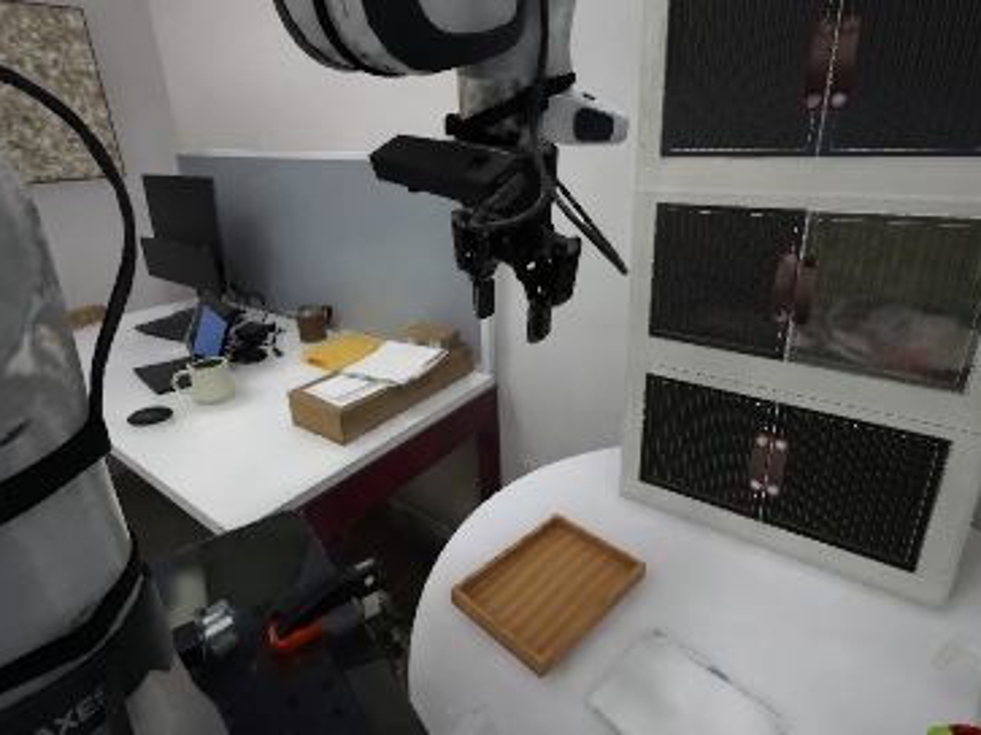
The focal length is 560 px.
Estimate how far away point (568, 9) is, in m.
0.388
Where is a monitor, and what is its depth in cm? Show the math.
Pixel: (168, 204)
Edges: (185, 176), (185, 285)
Apparent span = 285 - 176 = 109 px
Physical span ~ 37.0 cm
Distance from the camera = focal length * physical span / apparent span = 560 * 37.0 / 109 = 190.1 cm
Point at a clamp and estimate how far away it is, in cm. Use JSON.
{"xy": [385, 630], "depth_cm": 52.7}
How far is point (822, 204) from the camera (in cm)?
68.7
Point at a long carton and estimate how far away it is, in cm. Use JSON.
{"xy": [331, 428], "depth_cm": 118.7}
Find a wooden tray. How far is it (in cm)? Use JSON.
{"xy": [549, 576], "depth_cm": 82.7}
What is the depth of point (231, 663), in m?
0.451
